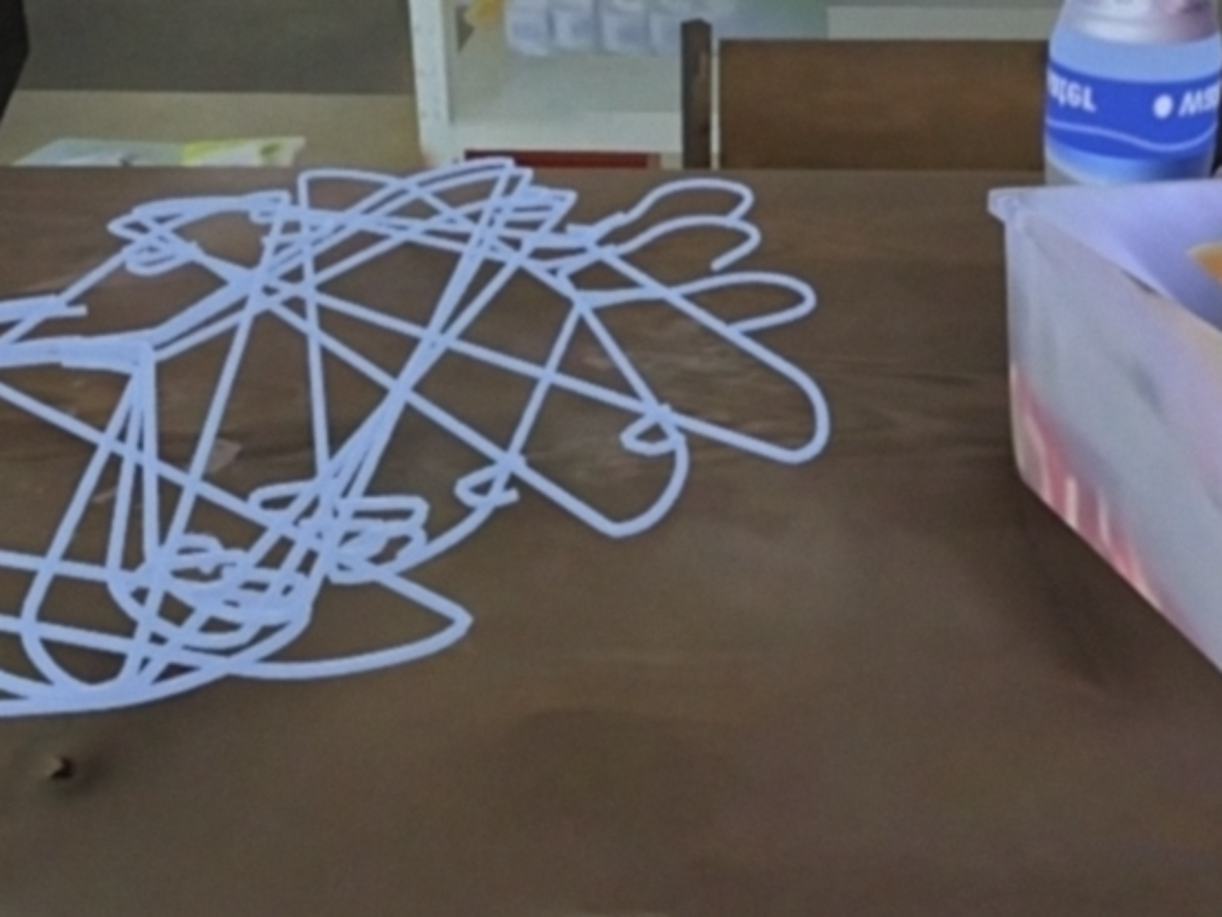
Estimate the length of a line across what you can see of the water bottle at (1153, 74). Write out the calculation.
Physical size: about 6.7 cm
Edge pixels: (1047, 68), (1221, 78)
Size in the image = sqrt((1221 - 1047)^2 + (78 - 68)^2) = 174 px
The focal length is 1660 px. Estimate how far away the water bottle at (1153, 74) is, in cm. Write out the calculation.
Depth = focal length * physical size / size in the image = 1660 * 6.7 / 174 = 63.9 cm
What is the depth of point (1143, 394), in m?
0.562
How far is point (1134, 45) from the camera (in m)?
0.631
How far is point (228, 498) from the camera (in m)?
0.632
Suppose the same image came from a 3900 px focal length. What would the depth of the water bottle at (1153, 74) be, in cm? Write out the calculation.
Depth = focal length * physical size / size in the image = 3900 * 6.7 / 174 = 150.2 cm
